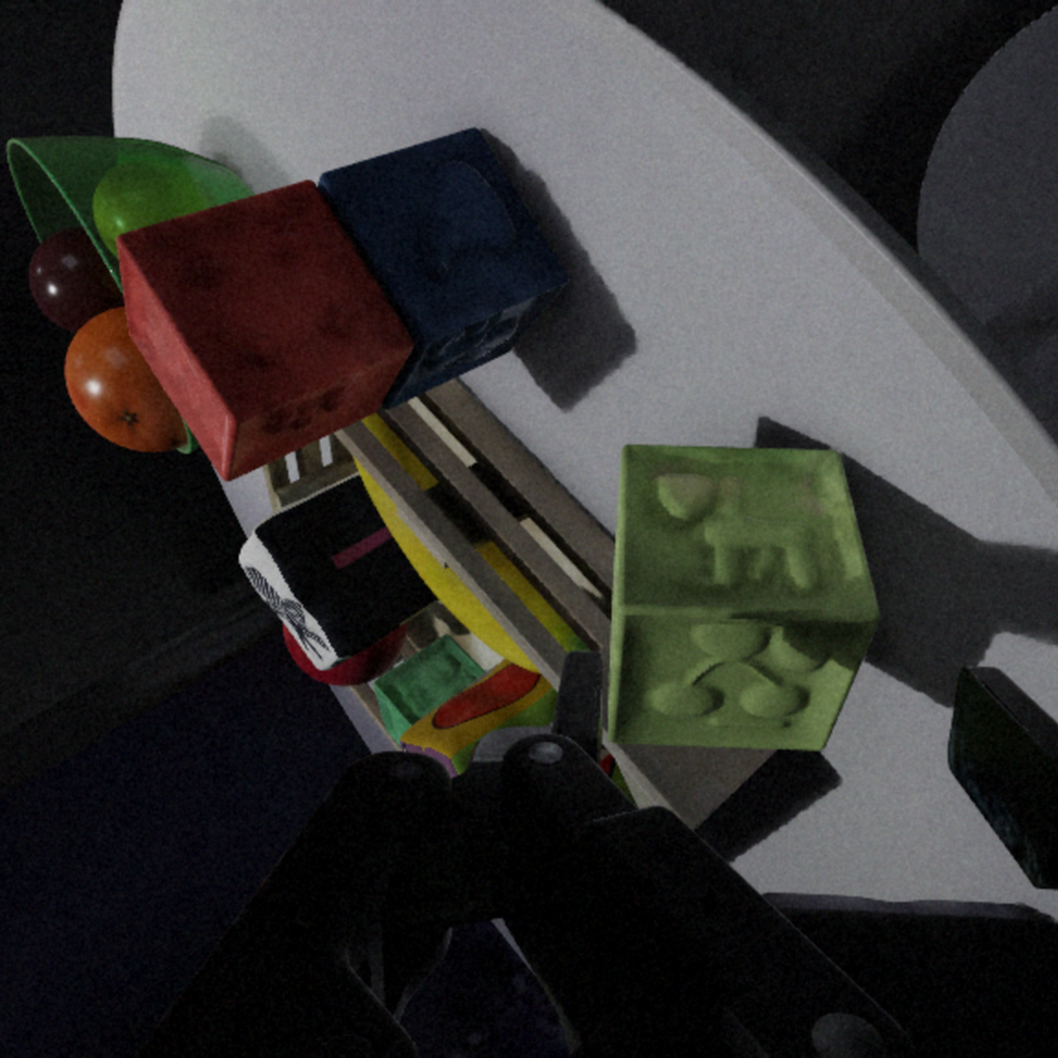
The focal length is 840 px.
For the light green cube at pixel [722, 649], the width is 0.05 metres.
Between the light green cube at pixel [722, 649] and the red cube at pixel [324, 342], the more distant from the lens is the red cube.
